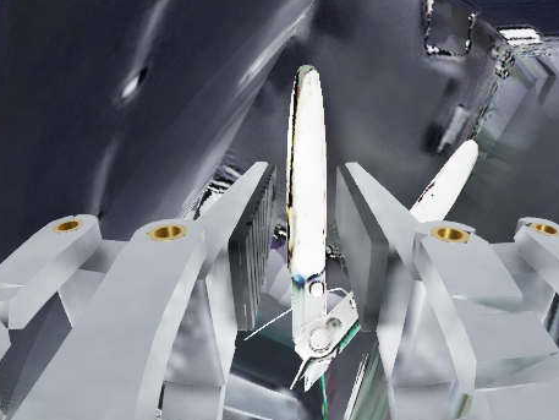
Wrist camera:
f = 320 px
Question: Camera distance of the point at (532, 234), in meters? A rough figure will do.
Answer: 0.04 meters

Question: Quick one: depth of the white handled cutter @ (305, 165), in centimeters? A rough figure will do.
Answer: 11 centimeters

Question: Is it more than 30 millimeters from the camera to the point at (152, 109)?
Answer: Yes

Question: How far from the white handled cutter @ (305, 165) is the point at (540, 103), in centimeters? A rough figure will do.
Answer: 10 centimeters

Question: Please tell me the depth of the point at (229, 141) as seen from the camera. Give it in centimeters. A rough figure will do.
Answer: 13 centimeters

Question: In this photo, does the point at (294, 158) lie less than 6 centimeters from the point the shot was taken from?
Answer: No

